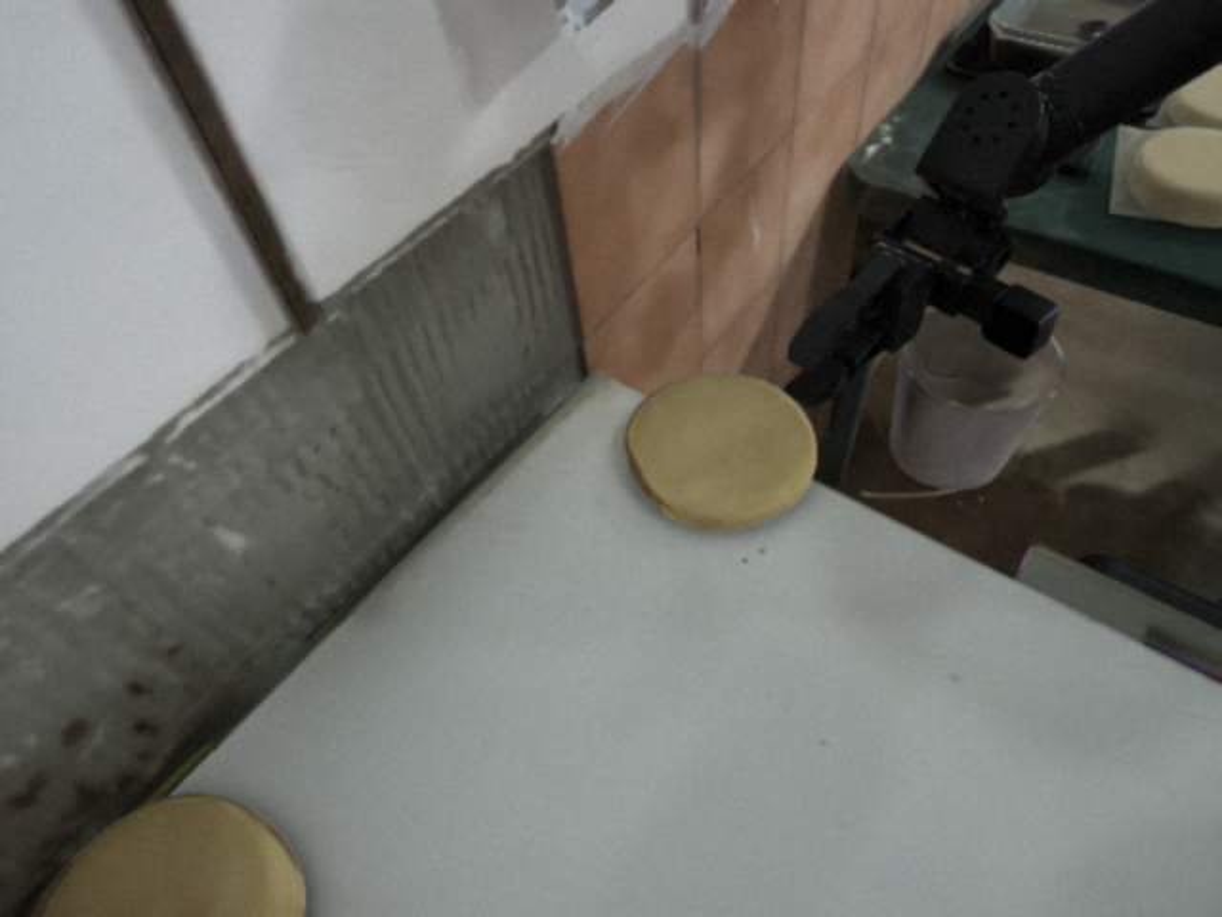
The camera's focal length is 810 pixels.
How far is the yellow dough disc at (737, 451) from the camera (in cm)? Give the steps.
Real size ≈ 14.6 cm
Edges: (626, 451), (816, 451)
Size in the image = 816 - 626 = 190 px
Depth = focal length × real size / size in the image = 810 × 14.6 / 190 = 62.2 cm
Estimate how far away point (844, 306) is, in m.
0.66
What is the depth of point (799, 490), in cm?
60.1
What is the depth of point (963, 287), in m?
0.71
